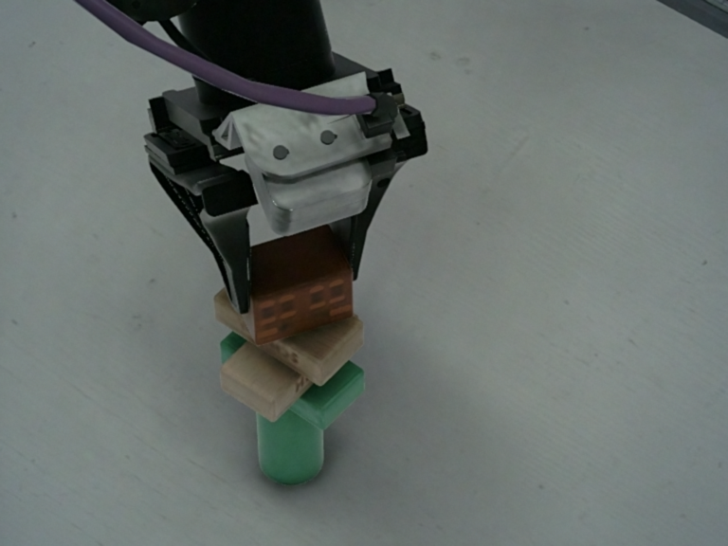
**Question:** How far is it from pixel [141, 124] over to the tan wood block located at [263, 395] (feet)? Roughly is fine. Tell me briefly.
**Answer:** approx 1 foot

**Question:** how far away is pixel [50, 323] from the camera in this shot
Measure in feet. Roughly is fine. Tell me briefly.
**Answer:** 5 feet or so.

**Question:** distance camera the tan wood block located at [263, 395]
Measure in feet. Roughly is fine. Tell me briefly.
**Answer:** 4 feet from the camera.

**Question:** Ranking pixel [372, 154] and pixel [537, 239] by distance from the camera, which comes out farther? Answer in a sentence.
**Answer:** Pixel [537, 239] lies farther out.

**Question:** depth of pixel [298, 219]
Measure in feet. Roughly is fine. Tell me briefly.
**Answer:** Approximately 4 feet.

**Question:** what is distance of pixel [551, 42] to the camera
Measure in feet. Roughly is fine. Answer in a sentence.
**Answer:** It's about 5 feet away.

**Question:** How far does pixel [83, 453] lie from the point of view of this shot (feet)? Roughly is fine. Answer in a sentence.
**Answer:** It's about 5 feet away.

